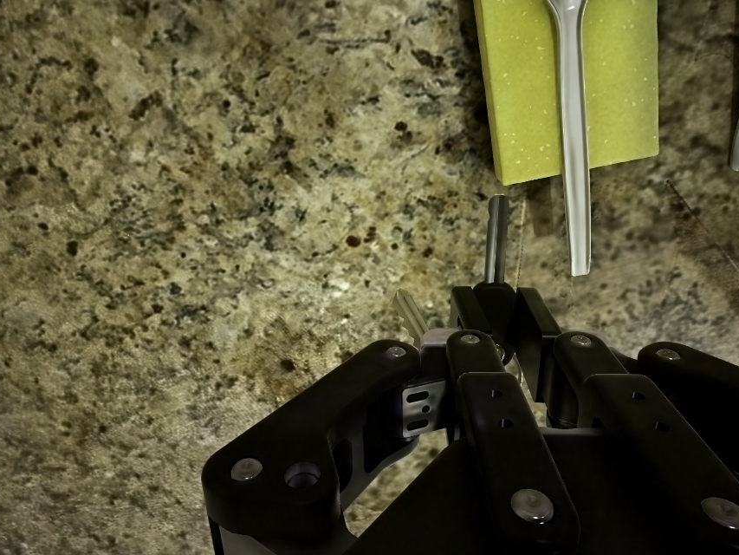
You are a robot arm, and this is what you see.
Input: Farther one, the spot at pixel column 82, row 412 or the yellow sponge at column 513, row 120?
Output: spot at pixel column 82, row 412
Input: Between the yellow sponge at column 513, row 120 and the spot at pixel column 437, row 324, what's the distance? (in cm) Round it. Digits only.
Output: 12
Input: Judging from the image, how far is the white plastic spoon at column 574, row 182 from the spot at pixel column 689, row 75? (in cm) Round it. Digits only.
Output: 7
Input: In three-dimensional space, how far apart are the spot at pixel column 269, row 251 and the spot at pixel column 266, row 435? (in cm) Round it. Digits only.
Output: 18
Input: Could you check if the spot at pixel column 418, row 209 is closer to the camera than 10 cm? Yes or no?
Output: No.
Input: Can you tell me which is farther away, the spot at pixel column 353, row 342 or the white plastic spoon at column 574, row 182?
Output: spot at pixel column 353, row 342
